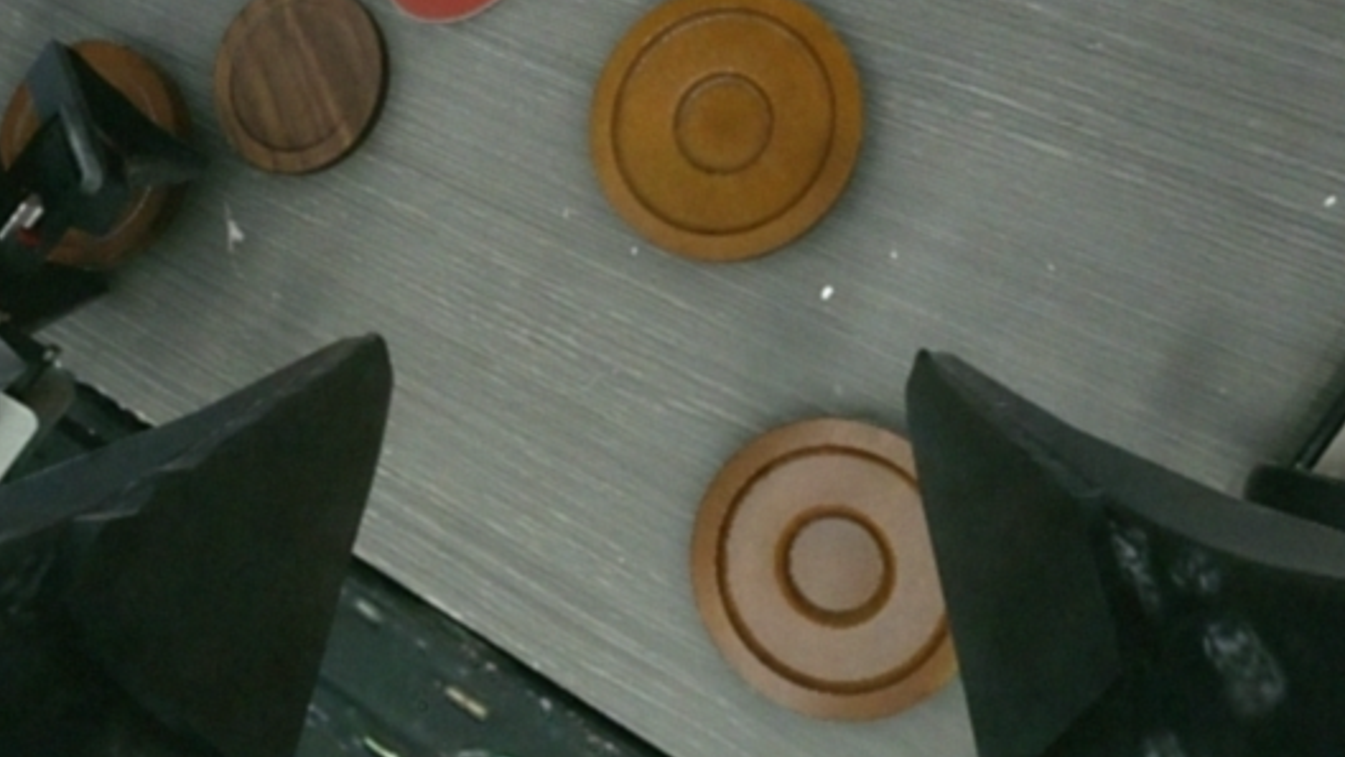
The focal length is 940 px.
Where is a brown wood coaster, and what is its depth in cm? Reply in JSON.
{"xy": [714, 70], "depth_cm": 37.1}
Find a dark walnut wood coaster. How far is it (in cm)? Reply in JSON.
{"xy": [268, 80], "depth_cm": 42.8}
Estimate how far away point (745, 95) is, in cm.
37.0
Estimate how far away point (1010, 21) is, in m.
0.350
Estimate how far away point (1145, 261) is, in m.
0.333
